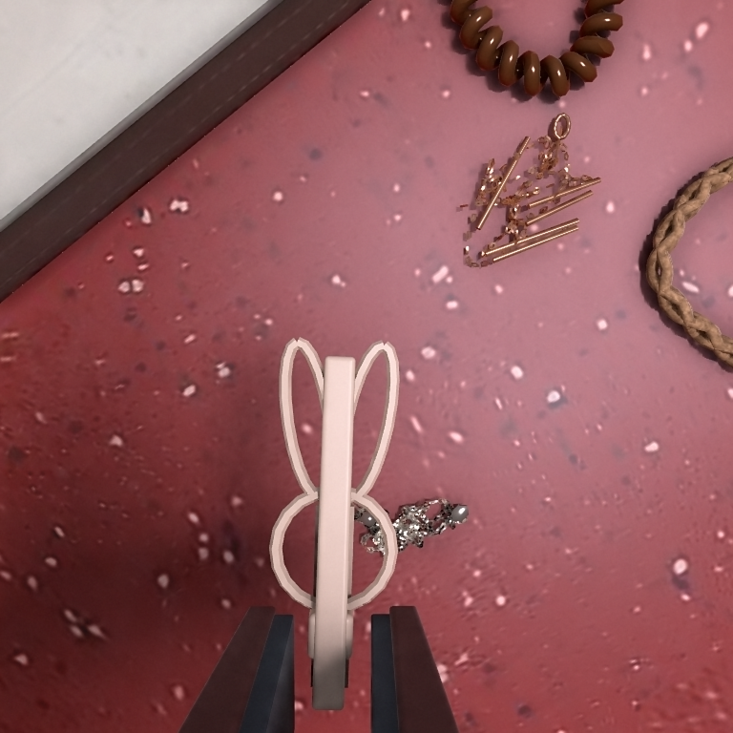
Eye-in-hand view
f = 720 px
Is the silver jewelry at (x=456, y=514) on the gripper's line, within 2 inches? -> yes
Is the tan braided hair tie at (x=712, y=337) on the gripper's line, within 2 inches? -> no
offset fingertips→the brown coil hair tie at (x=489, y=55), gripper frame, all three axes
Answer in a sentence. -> Go 1.4 inches right, 4.7 inches up and 2.9 inches forward.
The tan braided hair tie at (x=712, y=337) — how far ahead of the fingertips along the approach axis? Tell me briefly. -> 2.9 inches from the fingertips.
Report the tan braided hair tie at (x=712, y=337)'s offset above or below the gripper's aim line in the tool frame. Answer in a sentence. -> In the gripper frame, the vertical correction needed to align with the tan braided hair tie at (x=712, y=337) is 2.0 inches up.
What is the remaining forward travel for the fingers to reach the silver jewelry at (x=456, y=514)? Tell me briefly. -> About 3.1 inches.
